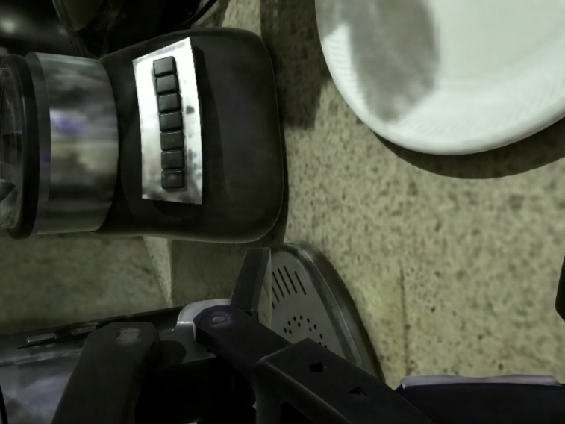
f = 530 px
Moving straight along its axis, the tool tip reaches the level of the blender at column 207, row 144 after 21.8 cm.
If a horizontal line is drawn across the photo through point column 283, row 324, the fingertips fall above it.
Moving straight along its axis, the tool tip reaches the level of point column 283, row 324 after 17.9 cm.
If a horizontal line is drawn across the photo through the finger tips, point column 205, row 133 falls above it.
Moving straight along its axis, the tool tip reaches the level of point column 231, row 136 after 22.5 cm.
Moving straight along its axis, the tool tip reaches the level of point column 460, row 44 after 14.1 cm.
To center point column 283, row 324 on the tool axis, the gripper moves 5.2 cm left and 13.9 cm down.
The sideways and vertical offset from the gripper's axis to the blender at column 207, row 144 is 10.4 cm left and 1.4 cm down.
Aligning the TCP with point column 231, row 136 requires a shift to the left.
